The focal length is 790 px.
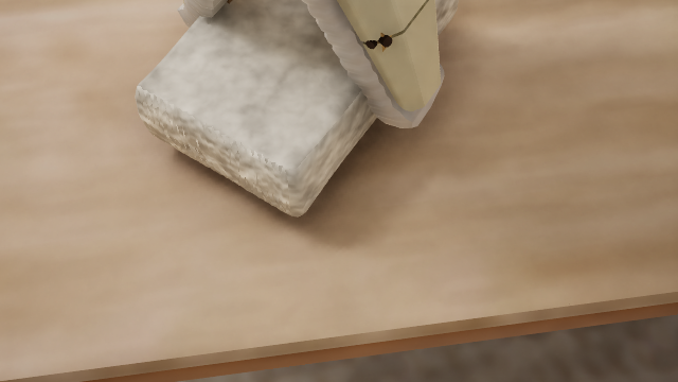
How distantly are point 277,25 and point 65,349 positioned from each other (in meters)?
0.126

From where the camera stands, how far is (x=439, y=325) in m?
0.256

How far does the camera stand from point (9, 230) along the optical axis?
0.898 feet

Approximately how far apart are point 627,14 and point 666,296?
0.400ft

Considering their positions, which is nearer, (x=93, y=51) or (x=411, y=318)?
(x=411, y=318)

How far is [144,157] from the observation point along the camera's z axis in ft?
0.946

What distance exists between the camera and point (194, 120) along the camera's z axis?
0.251 m

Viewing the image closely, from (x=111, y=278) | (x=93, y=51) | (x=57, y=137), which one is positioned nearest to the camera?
(x=111, y=278)

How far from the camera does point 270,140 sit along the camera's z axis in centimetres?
24.6

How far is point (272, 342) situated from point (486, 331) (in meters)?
0.072

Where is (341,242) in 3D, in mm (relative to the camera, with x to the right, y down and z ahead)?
(1, 17, 269)

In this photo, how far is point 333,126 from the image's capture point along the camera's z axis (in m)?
0.248

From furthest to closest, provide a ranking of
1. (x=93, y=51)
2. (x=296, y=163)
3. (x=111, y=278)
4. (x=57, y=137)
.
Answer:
1. (x=93, y=51)
2. (x=57, y=137)
3. (x=111, y=278)
4. (x=296, y=163)

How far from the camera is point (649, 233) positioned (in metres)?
0.269

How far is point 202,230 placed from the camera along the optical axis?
27.2 cm

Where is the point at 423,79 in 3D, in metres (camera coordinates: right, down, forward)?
(0.027, -0.036, 0.253)

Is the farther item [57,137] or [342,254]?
[57,137]

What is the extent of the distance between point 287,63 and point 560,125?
0.346 ft

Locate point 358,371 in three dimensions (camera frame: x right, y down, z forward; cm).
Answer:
(1.8, 16.2, 70.8)

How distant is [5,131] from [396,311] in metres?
0.160

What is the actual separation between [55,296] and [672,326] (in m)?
0.619

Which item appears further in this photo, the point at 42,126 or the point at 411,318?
the point at 42,126

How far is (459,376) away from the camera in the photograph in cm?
70.5
